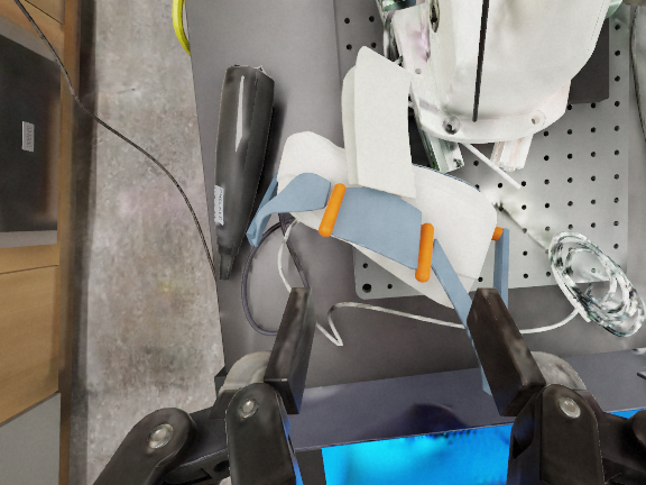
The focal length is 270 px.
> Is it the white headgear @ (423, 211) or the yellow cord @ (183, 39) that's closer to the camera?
the white headgear
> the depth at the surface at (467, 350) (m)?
about 0.299 m
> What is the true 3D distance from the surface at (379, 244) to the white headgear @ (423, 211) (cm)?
about 4.7 cm
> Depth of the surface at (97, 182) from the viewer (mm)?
about 1174 mm
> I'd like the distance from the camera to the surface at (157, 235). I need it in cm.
about 115.9 cm
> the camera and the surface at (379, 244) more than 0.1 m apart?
yes
